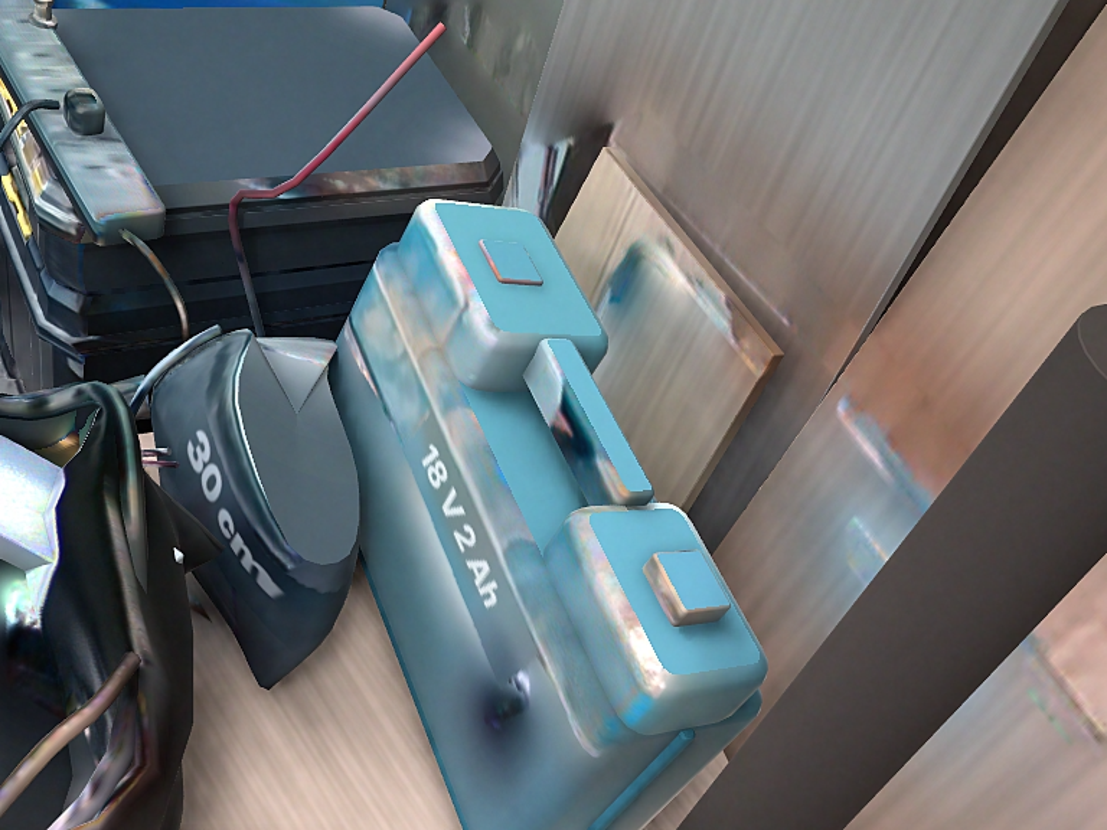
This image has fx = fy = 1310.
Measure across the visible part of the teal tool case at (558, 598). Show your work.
Physical span ≈ 46.9 cm
Endpoints: (412, 215), (645, 825)
Apparent span = √((645 - 412)² + (825 - 215)²) = 653 px
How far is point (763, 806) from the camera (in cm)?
55.6
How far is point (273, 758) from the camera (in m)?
0.928
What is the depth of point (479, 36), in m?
1.486
